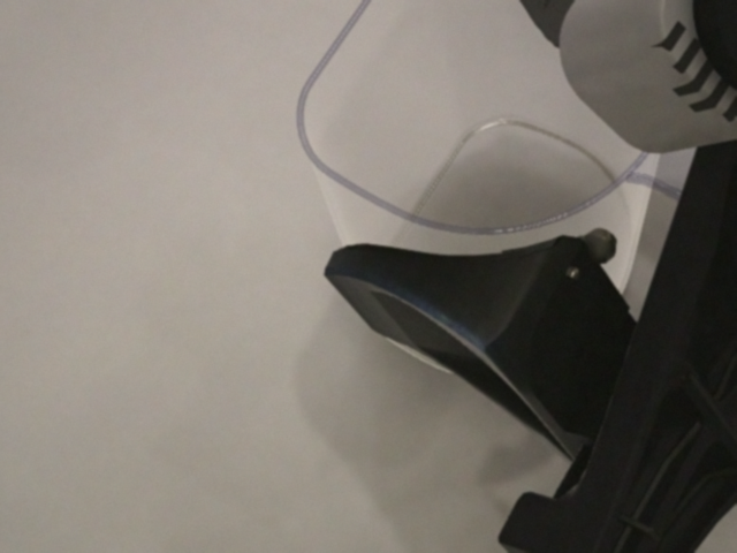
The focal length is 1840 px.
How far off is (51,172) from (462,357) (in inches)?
5.21

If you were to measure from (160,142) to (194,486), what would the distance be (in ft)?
0.279

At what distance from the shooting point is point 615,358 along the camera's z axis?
299 mm

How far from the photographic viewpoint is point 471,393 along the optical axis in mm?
400

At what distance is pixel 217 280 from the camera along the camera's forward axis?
0.416 metres

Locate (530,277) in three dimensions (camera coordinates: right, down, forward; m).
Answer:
(0.026, 0.000, 0.295)

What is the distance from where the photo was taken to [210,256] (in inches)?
16.47

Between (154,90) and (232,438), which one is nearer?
(232,438)

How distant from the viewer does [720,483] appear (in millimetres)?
298

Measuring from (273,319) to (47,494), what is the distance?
62mm

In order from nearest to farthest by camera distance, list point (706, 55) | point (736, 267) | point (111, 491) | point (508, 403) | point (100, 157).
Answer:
point (706, 55) → point (736, 267) → point (508, 403) → point (111, 491) → point (100, 157)

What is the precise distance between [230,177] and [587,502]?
172 mm

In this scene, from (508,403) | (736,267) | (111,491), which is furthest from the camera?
(111,491)

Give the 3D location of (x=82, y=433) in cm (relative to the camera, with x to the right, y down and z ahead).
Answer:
(-6.3, 3.5, 40.4)

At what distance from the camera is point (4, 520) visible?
0.397 metres

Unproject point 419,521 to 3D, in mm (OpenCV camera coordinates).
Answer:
(11, 52, 389)

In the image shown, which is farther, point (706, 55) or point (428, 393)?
point (428, 393)

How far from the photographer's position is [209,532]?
15.44 inches

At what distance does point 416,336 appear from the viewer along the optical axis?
0.348 meters

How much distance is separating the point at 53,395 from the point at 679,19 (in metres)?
0.225

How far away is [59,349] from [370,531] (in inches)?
3.25

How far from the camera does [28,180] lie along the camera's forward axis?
43.0cm

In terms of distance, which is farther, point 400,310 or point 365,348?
point 365,348
